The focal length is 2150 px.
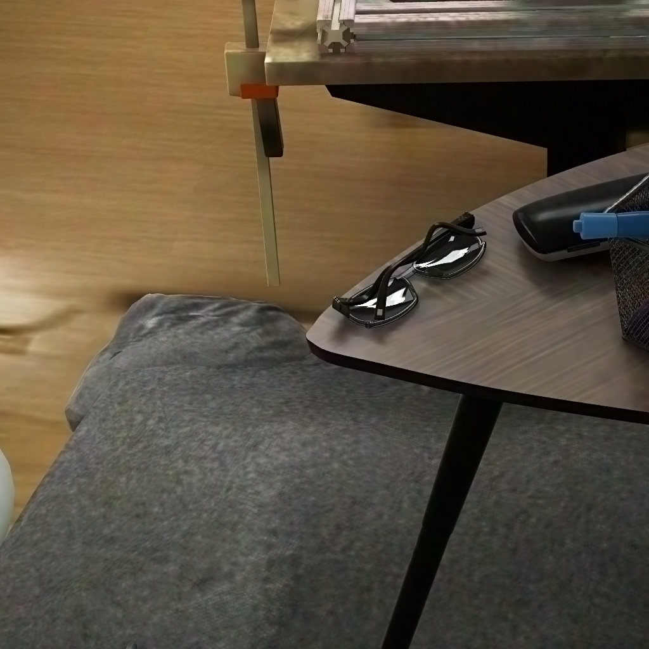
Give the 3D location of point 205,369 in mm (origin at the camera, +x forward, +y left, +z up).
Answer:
(2257, 126, -48)

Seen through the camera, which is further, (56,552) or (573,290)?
(56,552)

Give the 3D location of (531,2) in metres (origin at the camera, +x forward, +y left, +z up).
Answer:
(2.150, -0.207, 0.322)

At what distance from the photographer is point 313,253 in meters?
3.183

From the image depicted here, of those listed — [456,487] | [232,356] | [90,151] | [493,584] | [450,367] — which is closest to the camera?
[450,367]

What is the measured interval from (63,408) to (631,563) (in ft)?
3.785

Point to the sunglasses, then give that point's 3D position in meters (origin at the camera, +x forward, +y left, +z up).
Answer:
(439, 249), at (1.597, -0.086, 0.056)

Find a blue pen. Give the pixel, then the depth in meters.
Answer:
(632, 220), 1.414 meters

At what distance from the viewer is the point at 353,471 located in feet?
6.878

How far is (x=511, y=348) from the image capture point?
1.512m

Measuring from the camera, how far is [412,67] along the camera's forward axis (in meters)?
2.156

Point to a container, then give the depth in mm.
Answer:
[644, 344], 1498 mm

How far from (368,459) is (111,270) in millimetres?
1140

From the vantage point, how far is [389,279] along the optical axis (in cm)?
154.1

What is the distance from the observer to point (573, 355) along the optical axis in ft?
4.929

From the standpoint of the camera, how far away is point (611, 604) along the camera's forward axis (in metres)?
1.931

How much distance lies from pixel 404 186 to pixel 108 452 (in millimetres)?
1260

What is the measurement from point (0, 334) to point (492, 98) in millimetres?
1094

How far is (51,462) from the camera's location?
9.289ft

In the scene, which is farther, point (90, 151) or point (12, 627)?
point (90, 151)
